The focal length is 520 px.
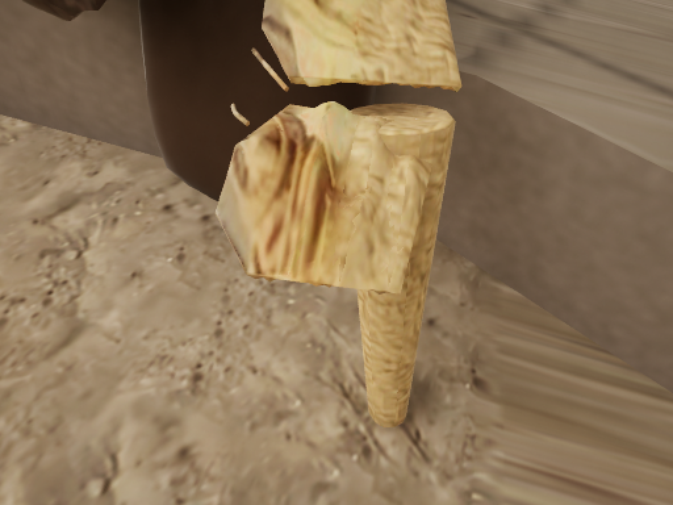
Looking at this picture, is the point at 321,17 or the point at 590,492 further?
the point at 590,492

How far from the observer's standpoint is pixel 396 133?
1.112 ft

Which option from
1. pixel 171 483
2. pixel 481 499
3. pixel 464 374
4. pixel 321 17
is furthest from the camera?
pixel 464 374

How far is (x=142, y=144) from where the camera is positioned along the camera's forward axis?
713 millimetres

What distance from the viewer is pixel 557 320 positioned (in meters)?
0.63

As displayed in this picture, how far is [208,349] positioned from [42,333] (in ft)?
0.54

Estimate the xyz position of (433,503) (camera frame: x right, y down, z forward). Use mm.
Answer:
(86, 224, 461)

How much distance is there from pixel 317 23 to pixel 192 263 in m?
0.34

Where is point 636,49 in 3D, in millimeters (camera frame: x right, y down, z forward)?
(383, -259, 658)

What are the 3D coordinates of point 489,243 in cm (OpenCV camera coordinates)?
(19.1, -1.1, 64.5)

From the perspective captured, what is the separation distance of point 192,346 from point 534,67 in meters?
0.48

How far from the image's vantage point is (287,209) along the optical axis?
306 mm

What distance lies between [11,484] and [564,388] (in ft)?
1.77

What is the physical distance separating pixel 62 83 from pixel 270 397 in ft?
1.62

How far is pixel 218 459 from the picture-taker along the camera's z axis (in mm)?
457

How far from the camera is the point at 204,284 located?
0.58 m

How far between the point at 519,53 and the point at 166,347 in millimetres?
510

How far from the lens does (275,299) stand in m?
0.59

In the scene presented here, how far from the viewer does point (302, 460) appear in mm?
468

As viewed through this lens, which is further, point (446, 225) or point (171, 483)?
point (446, 225)

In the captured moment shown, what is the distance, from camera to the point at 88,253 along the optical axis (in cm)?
58.9

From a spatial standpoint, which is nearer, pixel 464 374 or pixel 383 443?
pixel 383 443

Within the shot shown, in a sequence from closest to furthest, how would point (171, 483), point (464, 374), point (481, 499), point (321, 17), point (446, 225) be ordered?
point (321, 17), point (171, 483), point (481, 499), point (464, 374), point (446, 225)
